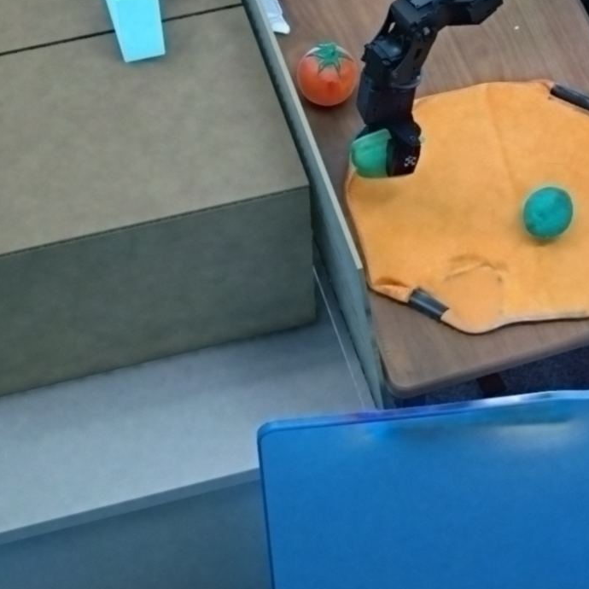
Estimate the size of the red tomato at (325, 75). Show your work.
Real size ~ 6.2 cm
Opposite edges: (305, 96), (349, 53)
Apparent size = sqrt((349 - 305)**2 + (96 - 53)**2) = 62 px
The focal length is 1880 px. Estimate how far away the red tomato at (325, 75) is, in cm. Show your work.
Distance = focal length * real size / apparent size = 1880 * 6.2 / 62 = 188.0 cm
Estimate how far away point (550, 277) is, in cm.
176.6
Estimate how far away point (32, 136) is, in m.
1.754
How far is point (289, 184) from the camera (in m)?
1.715
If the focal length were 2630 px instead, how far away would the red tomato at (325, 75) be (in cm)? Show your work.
Distance = focal length * real size / apparent size = 2630 * 6.2 / 62 = 263.0 cm
